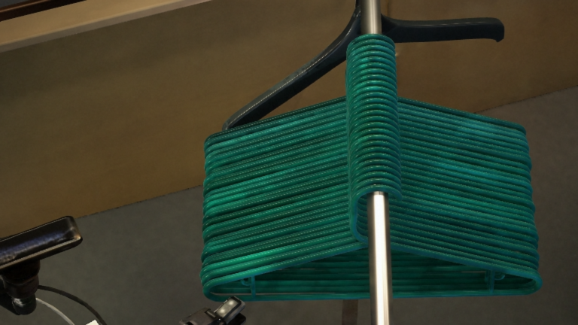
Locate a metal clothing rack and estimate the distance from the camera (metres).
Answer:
[378, 203], 2.452 metres

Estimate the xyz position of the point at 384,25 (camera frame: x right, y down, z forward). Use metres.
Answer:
(0.124, -0.180, 2.764)

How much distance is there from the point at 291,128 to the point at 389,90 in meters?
0.20

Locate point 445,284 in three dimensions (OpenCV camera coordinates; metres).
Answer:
(0.197, 0.153, 2.649)

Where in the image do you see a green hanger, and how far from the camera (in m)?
(208, 294), 2.627 m

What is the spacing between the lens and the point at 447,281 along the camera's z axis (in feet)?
8.69

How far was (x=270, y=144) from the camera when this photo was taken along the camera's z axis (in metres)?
2.70

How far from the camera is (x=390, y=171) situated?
97.59 inches

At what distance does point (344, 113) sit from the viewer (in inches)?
105.42

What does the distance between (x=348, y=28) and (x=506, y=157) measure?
264 mm

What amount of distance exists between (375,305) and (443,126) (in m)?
0.40

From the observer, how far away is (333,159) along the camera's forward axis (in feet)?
8.67

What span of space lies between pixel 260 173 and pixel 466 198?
10.28 inches

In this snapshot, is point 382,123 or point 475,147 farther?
point 475,147

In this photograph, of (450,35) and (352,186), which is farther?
(450,35)

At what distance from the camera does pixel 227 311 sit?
2604mm

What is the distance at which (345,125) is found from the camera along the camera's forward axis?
2.67 m

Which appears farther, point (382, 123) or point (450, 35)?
point (450, 35)

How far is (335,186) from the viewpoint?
102.94 inches
